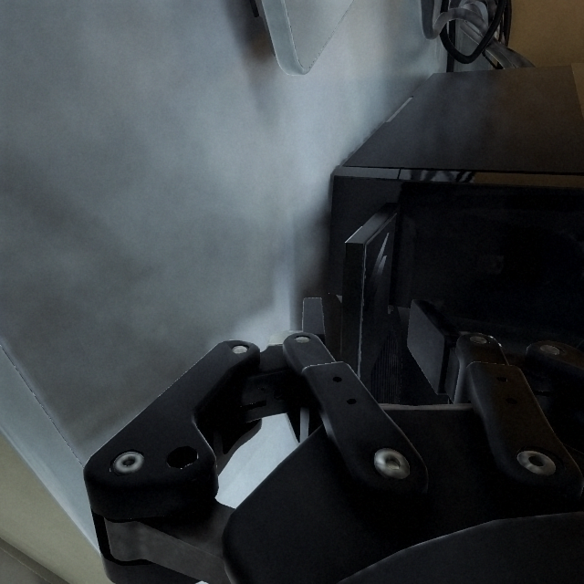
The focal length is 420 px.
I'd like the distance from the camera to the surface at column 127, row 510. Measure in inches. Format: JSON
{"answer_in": 2.9}

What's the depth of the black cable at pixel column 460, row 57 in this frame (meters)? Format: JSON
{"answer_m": 0.426}

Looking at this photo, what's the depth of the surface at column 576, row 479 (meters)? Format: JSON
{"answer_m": 0.067}

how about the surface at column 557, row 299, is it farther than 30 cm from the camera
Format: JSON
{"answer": false}

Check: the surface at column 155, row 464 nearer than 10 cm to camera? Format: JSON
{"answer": true}

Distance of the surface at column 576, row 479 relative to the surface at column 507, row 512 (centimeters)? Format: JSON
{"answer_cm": 1.2}

